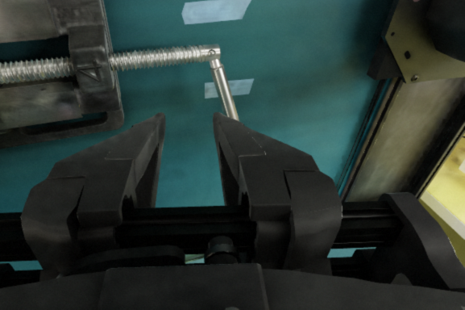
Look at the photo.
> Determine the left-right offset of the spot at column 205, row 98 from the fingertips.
Right by 1.4 centimetres.
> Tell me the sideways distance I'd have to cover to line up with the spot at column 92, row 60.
Left by 6.1 centimetres.
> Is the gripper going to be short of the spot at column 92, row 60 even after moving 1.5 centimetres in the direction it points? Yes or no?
Yes.
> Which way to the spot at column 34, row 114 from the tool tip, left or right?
Left.
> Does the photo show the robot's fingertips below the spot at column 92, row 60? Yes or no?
Yes.
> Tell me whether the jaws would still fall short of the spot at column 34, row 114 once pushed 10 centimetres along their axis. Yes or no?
No.
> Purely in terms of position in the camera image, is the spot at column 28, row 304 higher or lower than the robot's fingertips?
Lower.
